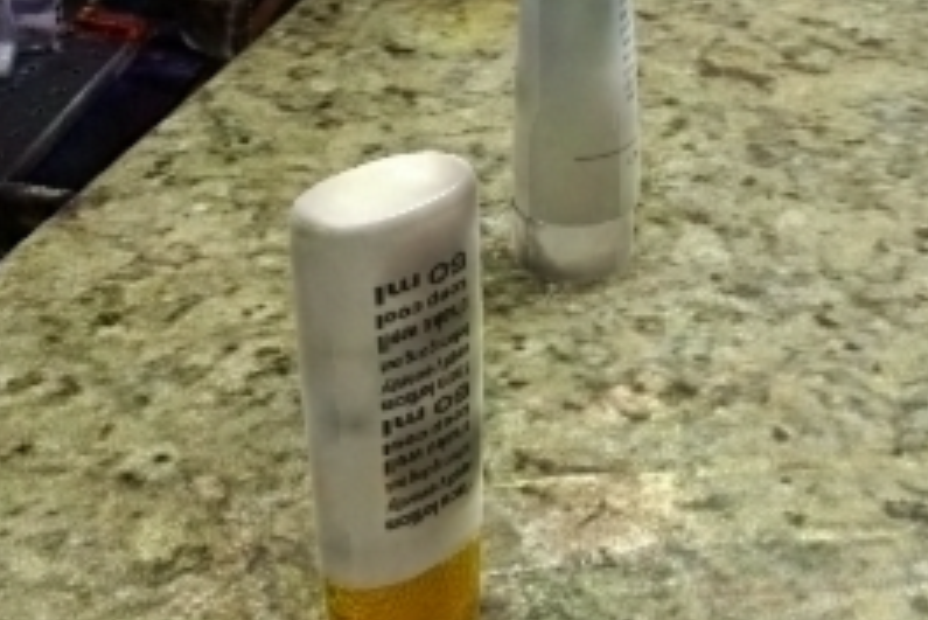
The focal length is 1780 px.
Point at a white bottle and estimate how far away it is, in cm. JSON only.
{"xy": [372, 232], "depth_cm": 32.5}
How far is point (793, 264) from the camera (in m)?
0.546
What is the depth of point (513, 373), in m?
0.500
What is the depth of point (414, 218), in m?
0.329
